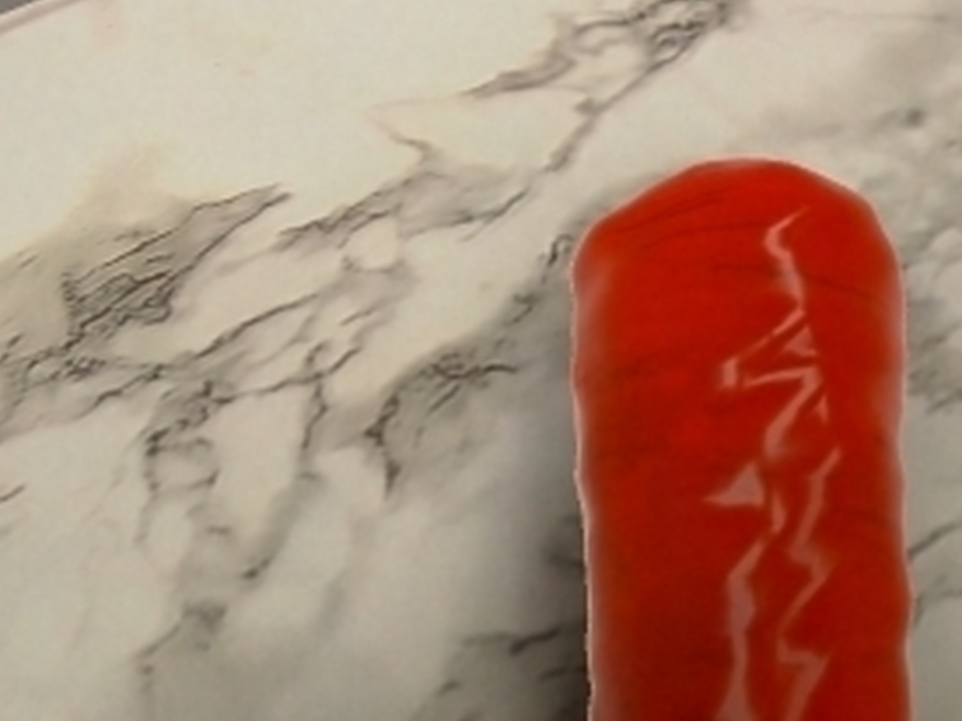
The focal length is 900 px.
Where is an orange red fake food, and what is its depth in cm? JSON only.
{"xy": [732, 533], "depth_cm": 9.1}
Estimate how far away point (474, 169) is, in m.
0.16
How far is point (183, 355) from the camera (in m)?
0.14
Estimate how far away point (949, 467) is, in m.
0.13
